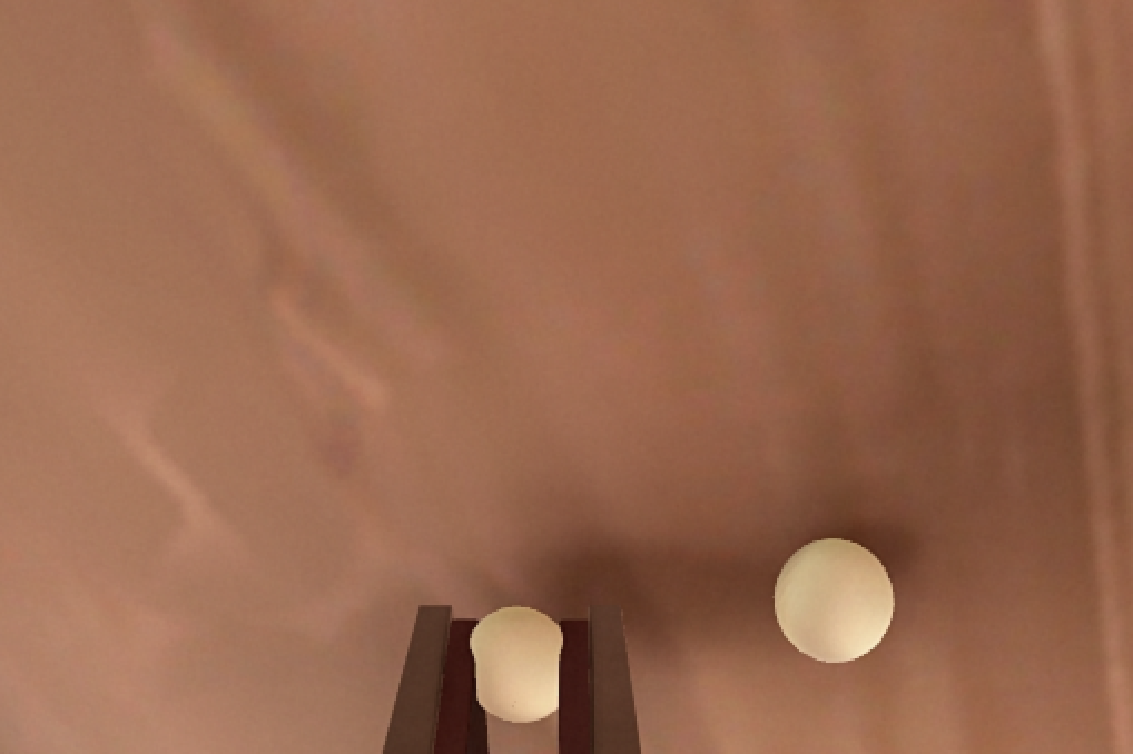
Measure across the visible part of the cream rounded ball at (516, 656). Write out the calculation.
Real span ≈ 1.2 cm
Endpoints: (516, 607), (516, 722)
Span in the image = 722 - 607 = 115 px
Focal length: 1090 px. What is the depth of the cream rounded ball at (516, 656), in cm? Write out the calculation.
Depth = focal length × real span / span in the image = 1090 × 1.2 / 115 = 11.4 cm
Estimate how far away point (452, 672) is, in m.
0.108
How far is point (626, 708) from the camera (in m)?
0.103
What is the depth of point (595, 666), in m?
0.108
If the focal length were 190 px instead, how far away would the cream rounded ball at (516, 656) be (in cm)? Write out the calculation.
Depth = focal length × real span / span in the image = 190 × 1.2 / 115 = 2.0 cm
